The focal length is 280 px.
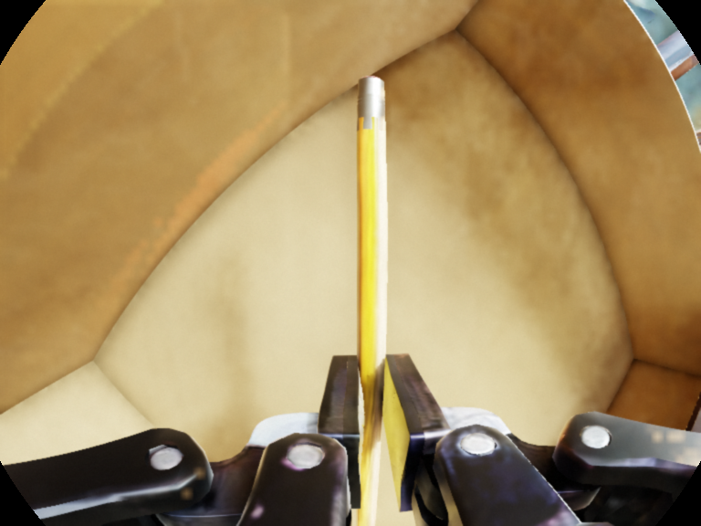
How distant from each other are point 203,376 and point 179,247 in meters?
0.062

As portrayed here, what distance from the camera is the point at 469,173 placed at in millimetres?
138

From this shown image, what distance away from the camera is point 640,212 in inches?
4.62

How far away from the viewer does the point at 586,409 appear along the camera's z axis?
174mm

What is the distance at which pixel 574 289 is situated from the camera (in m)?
0.159

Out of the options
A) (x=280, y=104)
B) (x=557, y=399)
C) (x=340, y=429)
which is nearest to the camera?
(x=340, y=429)

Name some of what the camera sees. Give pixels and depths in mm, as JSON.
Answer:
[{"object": "yellow pencil", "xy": [366, 112], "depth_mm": 64}]

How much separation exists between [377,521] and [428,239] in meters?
0.194

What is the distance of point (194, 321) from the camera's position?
4.44 inches

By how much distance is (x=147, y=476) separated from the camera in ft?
0.065

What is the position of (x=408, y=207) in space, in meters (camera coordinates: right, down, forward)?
(0.028, -0.027, 0.131)

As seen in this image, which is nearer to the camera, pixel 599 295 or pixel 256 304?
pixel 256 304

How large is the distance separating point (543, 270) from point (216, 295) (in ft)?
0.624

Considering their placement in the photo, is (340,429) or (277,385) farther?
(277,385)

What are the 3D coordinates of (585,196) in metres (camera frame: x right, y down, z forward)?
(0.184, -0.052, 0.158)

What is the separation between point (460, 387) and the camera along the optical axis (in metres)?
0.140

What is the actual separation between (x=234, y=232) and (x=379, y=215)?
3.03 inches

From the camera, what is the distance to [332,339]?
12.5 centimetres
